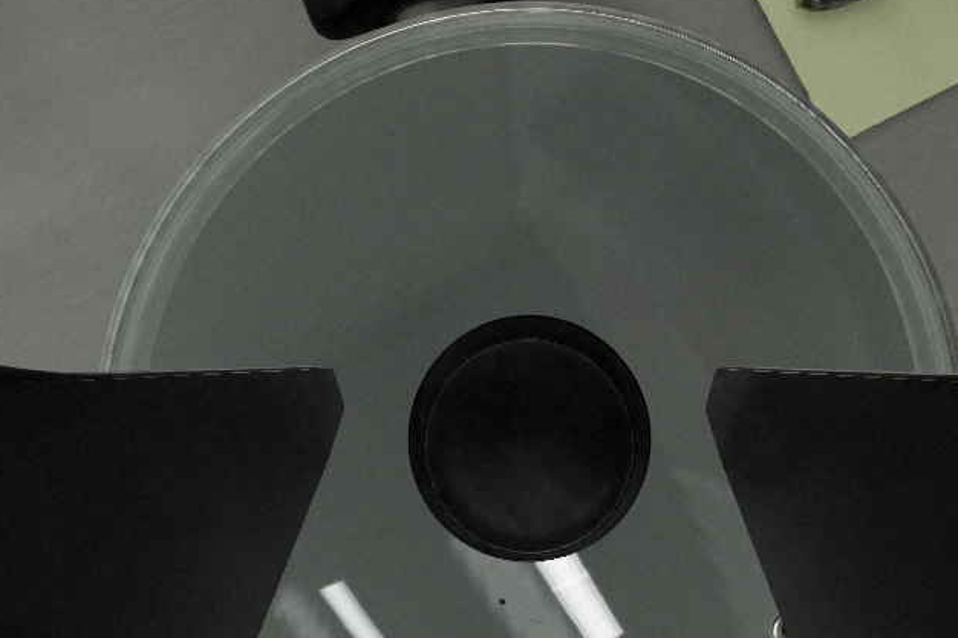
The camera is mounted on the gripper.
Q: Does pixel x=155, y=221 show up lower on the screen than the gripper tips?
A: No.
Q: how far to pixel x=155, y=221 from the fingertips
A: Approx. 12.4 cm.
